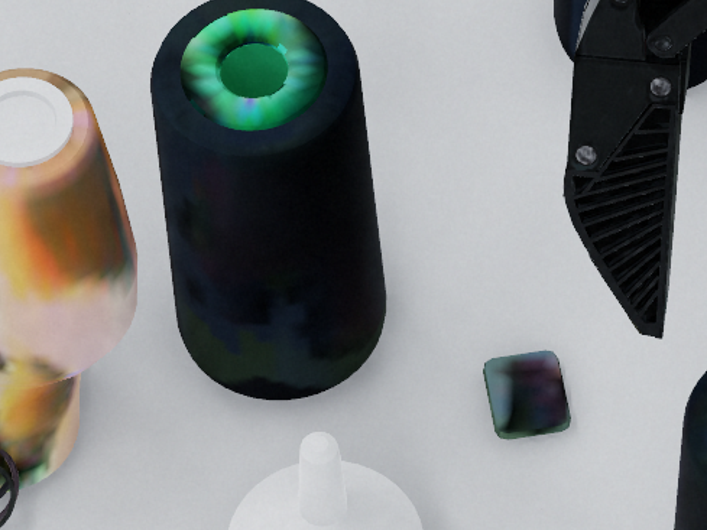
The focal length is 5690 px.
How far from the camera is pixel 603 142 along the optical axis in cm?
128.3

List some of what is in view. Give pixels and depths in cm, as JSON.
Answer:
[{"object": "small dark square", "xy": [526, 409], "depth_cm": 148.0}]

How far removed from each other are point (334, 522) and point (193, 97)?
4.35 inches

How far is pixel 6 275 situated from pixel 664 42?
220 millimetres

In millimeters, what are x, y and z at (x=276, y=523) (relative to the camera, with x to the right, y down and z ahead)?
(-19, 64, 1412)

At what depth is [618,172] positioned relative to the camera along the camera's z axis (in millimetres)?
1286

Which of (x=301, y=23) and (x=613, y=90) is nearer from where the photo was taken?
(x=613, y=90)

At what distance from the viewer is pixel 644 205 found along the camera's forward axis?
128.9cm

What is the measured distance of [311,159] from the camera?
1.400 meters

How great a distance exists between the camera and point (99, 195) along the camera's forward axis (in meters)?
1.417

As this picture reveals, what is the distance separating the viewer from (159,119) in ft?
4.606

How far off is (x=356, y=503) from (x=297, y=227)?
0.071 m

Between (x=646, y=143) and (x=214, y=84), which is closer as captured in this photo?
(x=646, y=143)

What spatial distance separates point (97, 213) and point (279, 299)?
0.057 meters

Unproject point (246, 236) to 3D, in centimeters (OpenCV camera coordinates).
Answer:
(-2.7, -0.7, 142.1)

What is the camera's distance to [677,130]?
50.50 inches

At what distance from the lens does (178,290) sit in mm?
1470
